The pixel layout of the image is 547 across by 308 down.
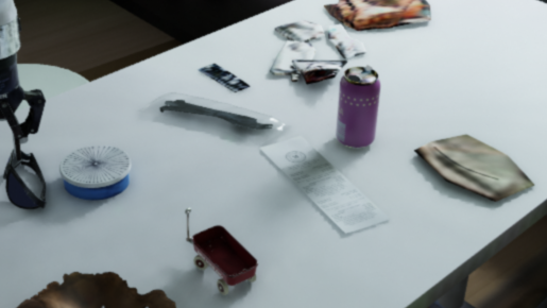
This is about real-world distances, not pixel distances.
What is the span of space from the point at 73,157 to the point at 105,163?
0.051 metres

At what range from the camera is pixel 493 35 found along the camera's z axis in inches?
72.99

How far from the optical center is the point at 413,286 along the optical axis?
1.219 metres

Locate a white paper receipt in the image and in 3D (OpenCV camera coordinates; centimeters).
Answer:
(317, 183), at (6.7, 4.5, 140.6)

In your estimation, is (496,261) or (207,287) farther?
(496,261)

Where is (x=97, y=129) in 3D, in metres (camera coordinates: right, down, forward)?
(-0.290, -0.041, 1.523)

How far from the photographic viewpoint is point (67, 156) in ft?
4.575

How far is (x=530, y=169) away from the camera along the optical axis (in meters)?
1.455

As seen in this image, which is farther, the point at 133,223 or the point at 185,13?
the point at 185,13

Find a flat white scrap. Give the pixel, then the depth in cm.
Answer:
(285, 64), 171.0 cm

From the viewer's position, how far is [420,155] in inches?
57.53

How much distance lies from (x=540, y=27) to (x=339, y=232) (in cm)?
83.2

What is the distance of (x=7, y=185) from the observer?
1.357 m

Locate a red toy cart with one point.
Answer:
(225,263)

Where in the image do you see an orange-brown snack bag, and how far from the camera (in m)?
(383,15), 1.872 m

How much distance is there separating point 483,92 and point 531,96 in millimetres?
86

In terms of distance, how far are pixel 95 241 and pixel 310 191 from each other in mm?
327

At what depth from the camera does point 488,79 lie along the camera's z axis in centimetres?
170.1

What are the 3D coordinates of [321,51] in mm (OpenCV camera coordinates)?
(92, -198, 1775)

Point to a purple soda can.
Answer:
[366, 95]

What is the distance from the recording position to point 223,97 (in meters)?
1.620

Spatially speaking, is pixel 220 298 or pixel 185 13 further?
pixel 185 13

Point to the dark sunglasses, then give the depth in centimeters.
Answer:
(19, 189), 133.0 centimeters
